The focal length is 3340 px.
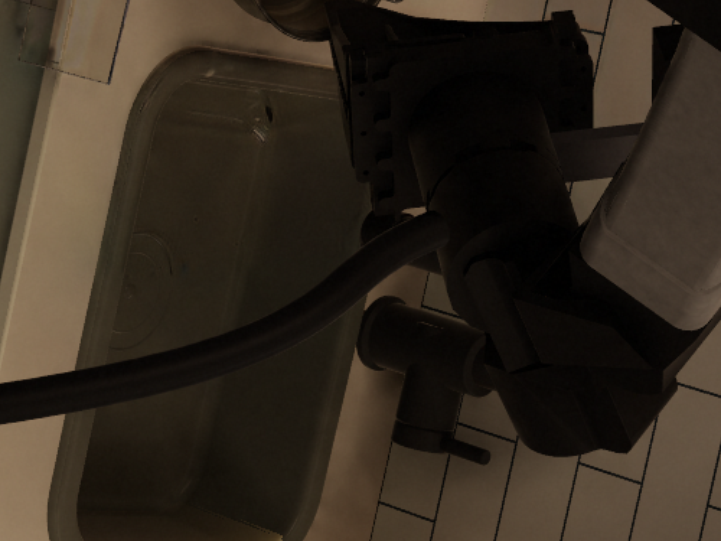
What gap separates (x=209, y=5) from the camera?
1472mm

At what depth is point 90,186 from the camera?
4.728 ft

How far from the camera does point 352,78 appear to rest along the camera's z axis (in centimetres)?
137.1

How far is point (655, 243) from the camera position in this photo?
1.20 m

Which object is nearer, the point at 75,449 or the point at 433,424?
the point at 75,449

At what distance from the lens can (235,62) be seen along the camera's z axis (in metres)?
1.49

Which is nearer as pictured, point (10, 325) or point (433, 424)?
point (10, 325)

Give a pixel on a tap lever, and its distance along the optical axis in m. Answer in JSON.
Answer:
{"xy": [434, 445], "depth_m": 1.583}

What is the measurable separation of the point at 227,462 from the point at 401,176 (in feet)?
0.90

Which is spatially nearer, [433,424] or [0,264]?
[0,264]

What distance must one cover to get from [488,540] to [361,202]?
0.567 ft

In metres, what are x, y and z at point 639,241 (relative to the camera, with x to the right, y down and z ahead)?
(0.100, -0.010, 1.204)

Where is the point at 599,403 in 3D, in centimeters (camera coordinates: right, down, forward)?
(9.5, 5.3, 132.6)

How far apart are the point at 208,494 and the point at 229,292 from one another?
0.10m

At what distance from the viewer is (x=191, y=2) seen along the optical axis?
1.46 metres

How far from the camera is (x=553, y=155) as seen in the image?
133.9 centimetres

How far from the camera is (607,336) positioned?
1.24 m

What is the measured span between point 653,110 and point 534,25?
249 mm
